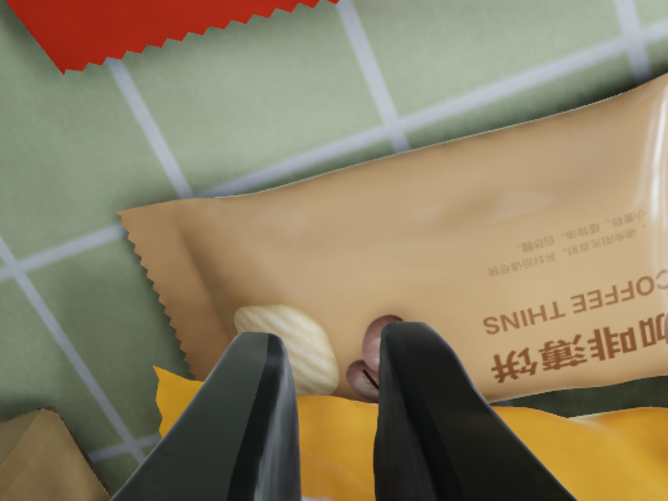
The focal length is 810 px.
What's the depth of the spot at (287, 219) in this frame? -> 13.4 cm
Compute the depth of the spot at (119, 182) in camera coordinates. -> 14.6 cm
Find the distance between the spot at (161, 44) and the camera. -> 11.3 cm
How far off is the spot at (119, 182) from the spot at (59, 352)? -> 4.3 cm
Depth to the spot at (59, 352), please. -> 16.6 cm
